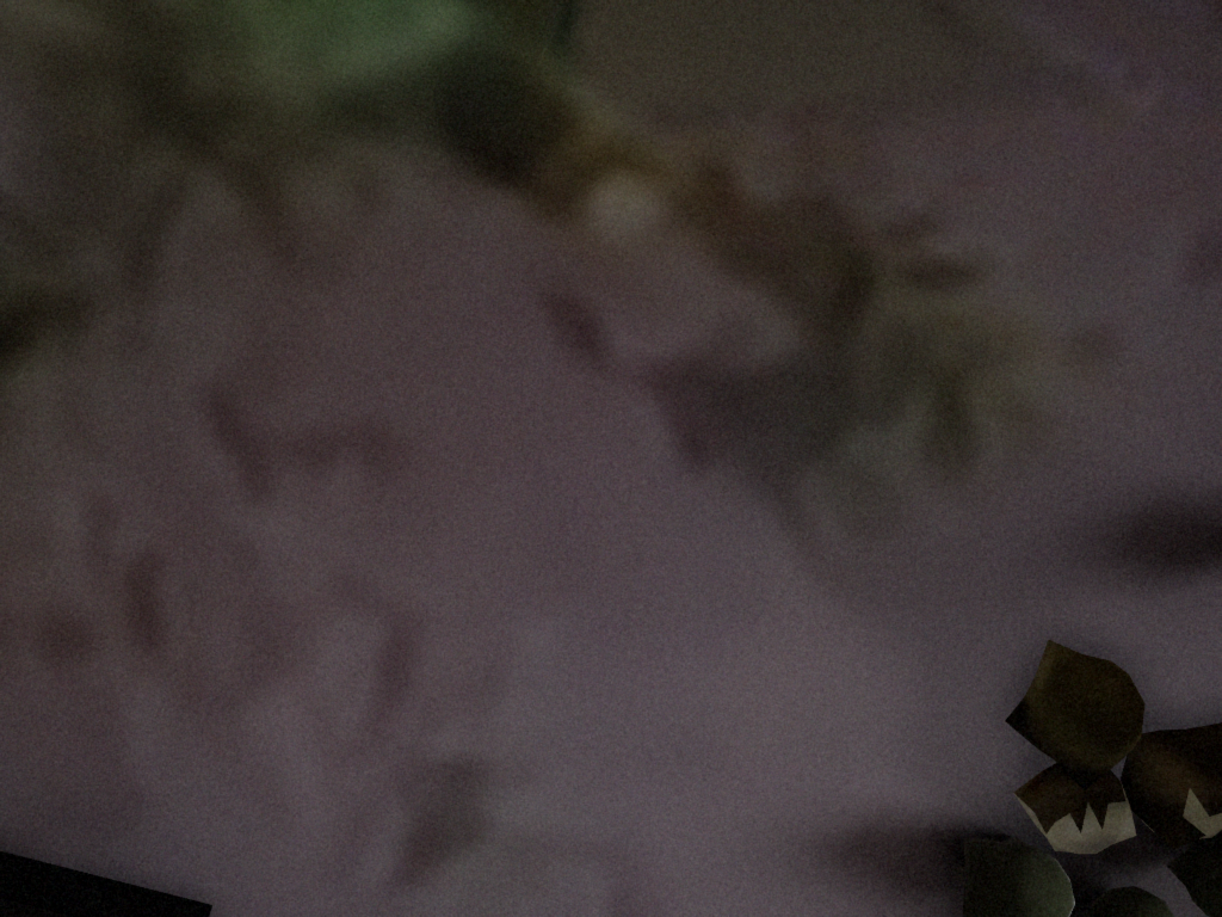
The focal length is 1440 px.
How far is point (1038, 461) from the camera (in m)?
0.169
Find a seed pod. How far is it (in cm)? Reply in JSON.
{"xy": [1062, 721], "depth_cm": 17.0}
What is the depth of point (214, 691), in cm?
18.4
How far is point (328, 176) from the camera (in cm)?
15.6
